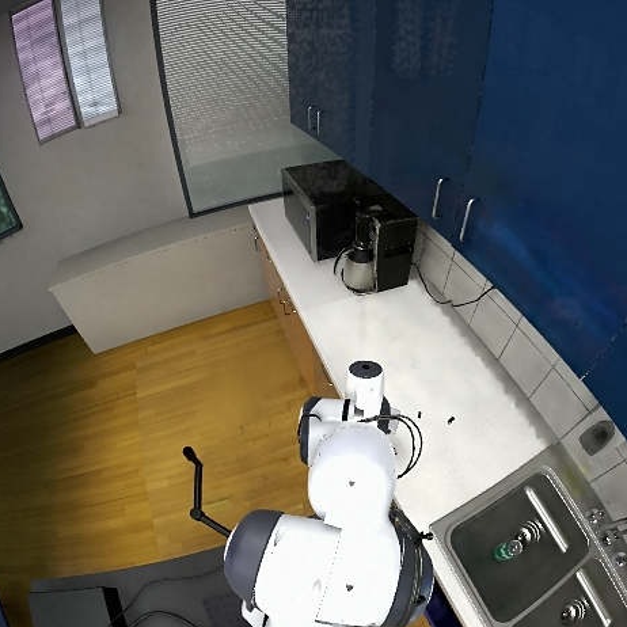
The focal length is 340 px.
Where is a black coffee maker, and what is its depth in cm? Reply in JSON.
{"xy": [392, 270], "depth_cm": 143.4}
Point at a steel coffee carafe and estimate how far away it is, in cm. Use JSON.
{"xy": [354, 272], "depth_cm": 144.3}
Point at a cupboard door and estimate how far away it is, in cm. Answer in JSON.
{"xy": [352, 33], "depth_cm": 78.3}
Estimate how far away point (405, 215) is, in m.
1.280
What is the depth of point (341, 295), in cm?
149.3
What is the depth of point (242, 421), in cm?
199.5
